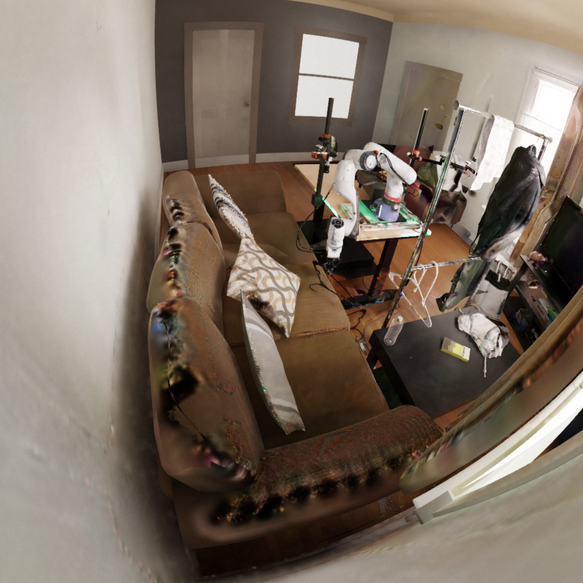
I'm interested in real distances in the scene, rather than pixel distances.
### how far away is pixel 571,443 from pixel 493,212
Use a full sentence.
Taking depth into account, pixel 493,212 and pixel 571,443 are 1.43 meters apart.

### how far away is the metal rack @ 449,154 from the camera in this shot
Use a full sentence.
The z-distance from the camera to the metal rack @ 449,154 is 0.98 meters.

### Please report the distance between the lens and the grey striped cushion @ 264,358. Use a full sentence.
In this image, the depth of the grey striped cushion @ 264,358 is roughly 1.19 meters.

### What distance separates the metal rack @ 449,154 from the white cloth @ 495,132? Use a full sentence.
Taking depth into account, the metal rack @ 449,154 and the white cloth @ 495,132 are 0.25 meters apart.

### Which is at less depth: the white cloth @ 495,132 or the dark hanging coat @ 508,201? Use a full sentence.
Between the dark hanging coat @ 508,201 and the white cloth @ 495,132, the nearer to the camera turns out to be the white cloth.

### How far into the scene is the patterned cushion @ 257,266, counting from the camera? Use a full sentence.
The camera sees the patterned cushion @ 257,266 at a depth of 1.54 meters.

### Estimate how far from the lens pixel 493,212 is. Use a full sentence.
In this image, the depth of pixel 493,212 is roughly 1.42 meters.

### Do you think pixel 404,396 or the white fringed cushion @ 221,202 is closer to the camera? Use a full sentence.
Of pixel 404,396 and the white fringed cushion @ 221,202, the camera is closer to pixel 404,396.

